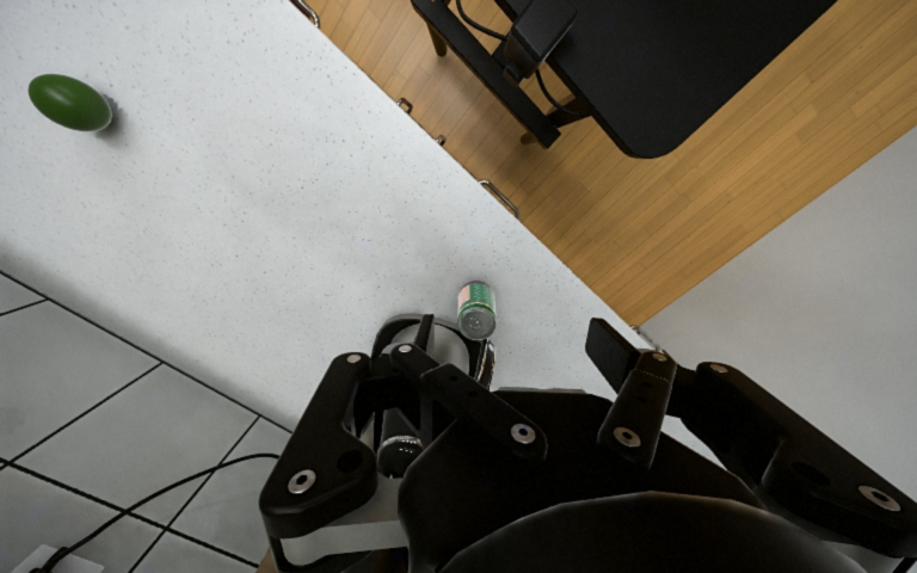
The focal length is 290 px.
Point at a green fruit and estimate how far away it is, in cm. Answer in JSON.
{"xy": [78, 106], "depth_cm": 33.8}
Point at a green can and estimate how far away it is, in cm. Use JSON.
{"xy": [472, 300], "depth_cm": 39.1}
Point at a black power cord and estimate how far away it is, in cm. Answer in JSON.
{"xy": [51, 561], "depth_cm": 31.5}
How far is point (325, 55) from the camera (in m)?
0.34
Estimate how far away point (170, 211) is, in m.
0.43
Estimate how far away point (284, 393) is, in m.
0.57
